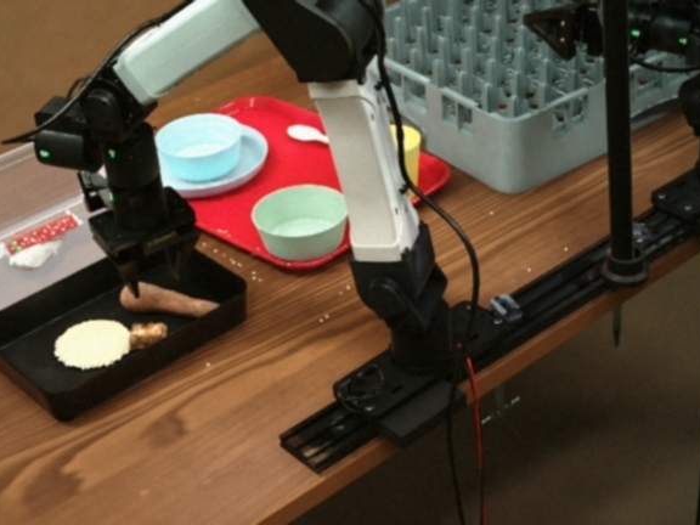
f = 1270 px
Query: Is distance camera to point (689, 56) smaller than 2.8 metres? (Y/N)
Result: Y
Query: When you look at this picture and think about how far things are from the camera, which would you say is nearer, the light blue bowl at (185, 153) or the cream rice disc at (107, 338)?
Result: The cream rice disc
Query: Is it the case that point (284, 258) lies farther from the camera than point (441, 497)? (Y/N)
Result: N
Query: Estimate depth: point (68, 503). Round it.
Result: 1.2 metres
Query: farther from camera: point (501, 83) than point (693, 439)? (Y/N)
Result: N
Query: Distance of point (122, 450) from the lens? Round it.
Result: 1.3 metres
